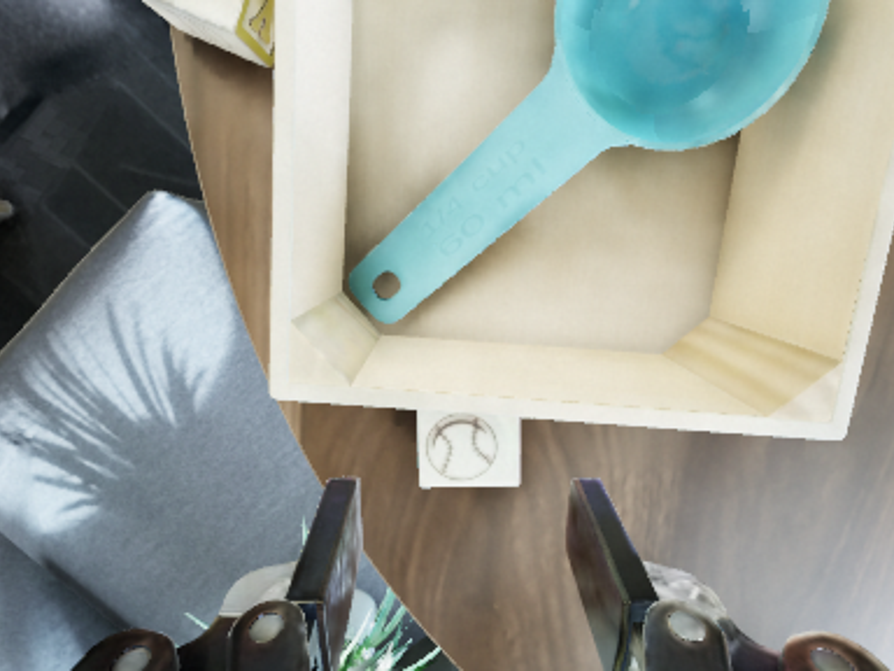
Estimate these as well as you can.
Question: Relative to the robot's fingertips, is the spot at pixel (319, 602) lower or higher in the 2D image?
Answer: The spot at pixel (319, 602) is lower in the 2D image.

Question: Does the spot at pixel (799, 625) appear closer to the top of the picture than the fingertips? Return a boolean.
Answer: False.

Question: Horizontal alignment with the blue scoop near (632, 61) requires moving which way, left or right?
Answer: The blue scoop near (632, 61)? right.

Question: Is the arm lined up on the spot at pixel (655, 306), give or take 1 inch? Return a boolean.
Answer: false

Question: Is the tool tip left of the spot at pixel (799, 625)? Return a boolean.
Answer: true

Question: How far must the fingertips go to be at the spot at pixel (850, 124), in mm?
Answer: Around 126 millimeters to the spot at pixel (850, 124).

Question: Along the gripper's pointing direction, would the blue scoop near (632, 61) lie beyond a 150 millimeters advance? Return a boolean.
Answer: false

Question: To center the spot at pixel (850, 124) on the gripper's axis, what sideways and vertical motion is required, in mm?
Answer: Go 86 millimeters right and 90 millimeters up.

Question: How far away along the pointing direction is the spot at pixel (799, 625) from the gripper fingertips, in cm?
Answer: Around 3.9 centimeters forward.

